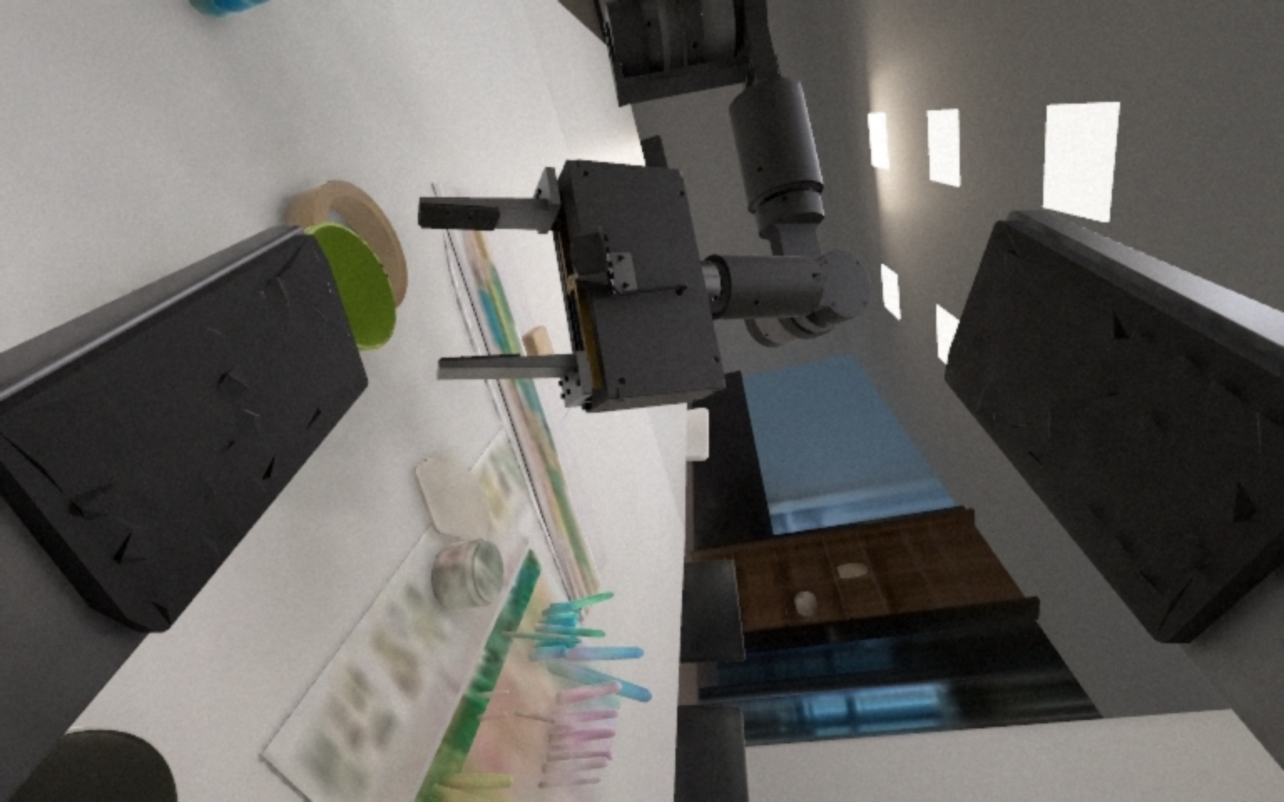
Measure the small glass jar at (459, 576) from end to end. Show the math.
Actual size: about 6.0 cm
Edges: (431, 581), (503, 569)
Size in the image = sqrt((503 - 431)^2 + (581 - 569)^2) = 73 px
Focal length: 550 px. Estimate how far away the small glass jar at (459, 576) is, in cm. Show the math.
Depth = focal length * actual size / size in the image = 550 * 6.0 / 73 = 45.2 cm
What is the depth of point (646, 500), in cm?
126.7
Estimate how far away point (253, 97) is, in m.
0.366
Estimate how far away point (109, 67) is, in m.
0.278
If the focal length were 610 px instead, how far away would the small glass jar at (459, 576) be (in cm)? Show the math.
Depth = focal length * actual size / size in the image = 610 * 6.0 / 73 = 50.1 cm
